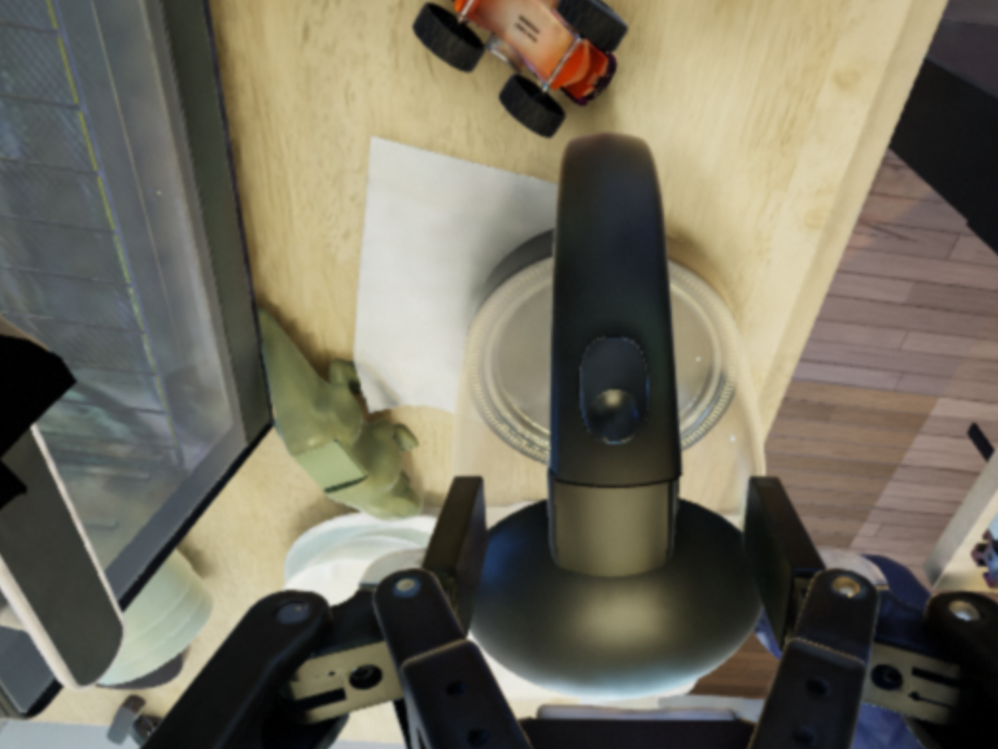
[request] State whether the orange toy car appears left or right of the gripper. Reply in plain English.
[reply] Easy: left.
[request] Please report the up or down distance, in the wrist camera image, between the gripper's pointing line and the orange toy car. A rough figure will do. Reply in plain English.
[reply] That's 5 in up, gripper frame.
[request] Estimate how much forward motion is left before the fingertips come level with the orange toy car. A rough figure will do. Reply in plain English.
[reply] Close to 6 in.
